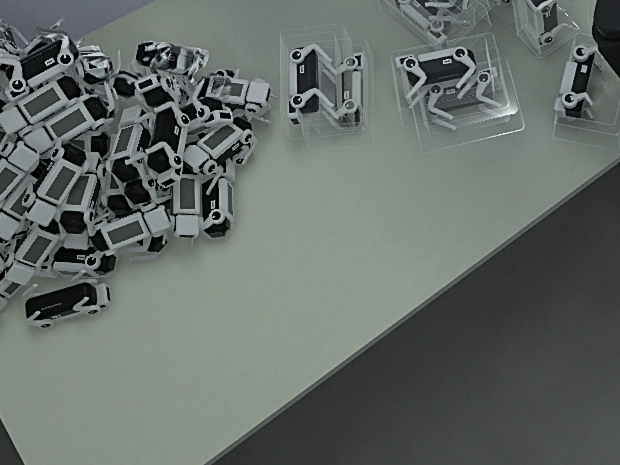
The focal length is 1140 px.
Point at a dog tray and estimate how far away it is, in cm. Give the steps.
Location: (472, 76)
Endpoints: (395, 89), (501, 69)
Size in pixels = √((501 − 395)² + (89 − 69)²) = 108 px
Physical size ≈ 16.2 cm
Distance = focal length × physical size ÷ size in pixels = 1140 × 16.2 ÷ 108 = 171.0 cm
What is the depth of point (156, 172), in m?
1.67
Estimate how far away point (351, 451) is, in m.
2.34
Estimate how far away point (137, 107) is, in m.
1.72
